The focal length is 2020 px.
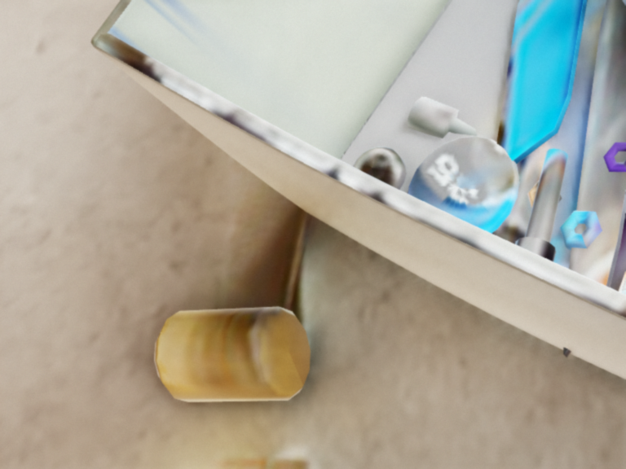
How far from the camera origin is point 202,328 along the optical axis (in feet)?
1.849

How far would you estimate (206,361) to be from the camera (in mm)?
559

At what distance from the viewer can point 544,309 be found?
0.463m

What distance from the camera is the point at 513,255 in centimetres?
42.4

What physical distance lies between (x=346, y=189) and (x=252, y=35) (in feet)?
0.332

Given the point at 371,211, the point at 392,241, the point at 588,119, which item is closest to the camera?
the point at 371,211

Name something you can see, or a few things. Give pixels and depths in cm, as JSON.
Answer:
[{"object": "golden brown cylinder", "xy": [187, 367], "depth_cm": 56.3}, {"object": "blue strip", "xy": [555, 52], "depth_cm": 56.4}]

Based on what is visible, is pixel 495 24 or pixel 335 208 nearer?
pixel 335 208

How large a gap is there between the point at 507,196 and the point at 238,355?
0.281 ft

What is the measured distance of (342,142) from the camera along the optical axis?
23.28 inches

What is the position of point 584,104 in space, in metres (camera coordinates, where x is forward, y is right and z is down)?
(0.556, 0.075, -0.036)

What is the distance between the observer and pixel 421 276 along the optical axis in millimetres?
562

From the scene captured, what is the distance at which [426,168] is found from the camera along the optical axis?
568mm

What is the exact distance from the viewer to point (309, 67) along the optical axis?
56.7 centimetres

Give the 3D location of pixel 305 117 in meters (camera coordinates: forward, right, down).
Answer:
(0.575, -0.002, -0.033)

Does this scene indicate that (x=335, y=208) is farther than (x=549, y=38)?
No

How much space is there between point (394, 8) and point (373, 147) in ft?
0.136

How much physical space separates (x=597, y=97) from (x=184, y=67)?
0.113 metres
